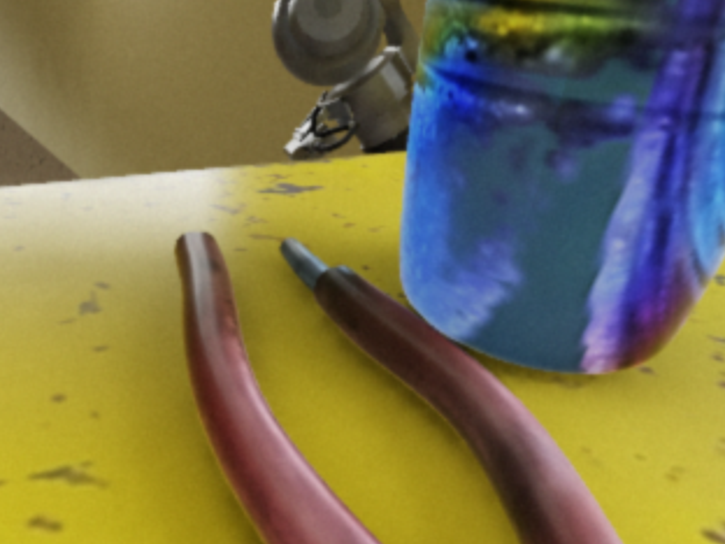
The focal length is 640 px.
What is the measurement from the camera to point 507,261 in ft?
0.451

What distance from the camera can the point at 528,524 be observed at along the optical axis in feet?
0.314

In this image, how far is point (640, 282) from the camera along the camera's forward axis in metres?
0.137

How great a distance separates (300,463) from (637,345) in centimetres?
8.6

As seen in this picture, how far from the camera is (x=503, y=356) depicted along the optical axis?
149 mm

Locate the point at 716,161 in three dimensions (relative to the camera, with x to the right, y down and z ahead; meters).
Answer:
(0.059, -0.019, 0.127)

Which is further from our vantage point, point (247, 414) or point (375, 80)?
point (375, 80)

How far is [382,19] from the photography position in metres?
0.554

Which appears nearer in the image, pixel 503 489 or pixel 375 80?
pixel 503 489

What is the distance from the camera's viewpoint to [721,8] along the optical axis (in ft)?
0.373

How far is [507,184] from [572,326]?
3.3 centimetres

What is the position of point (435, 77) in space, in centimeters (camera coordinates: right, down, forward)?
(1.3, -3.9, 13.9)

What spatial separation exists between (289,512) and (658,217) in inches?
3.44

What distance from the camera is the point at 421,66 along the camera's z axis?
0.480 feet

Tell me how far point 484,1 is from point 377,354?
0.070 m

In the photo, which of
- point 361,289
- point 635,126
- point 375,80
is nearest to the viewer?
point 635,126

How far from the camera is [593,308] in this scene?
0.138m
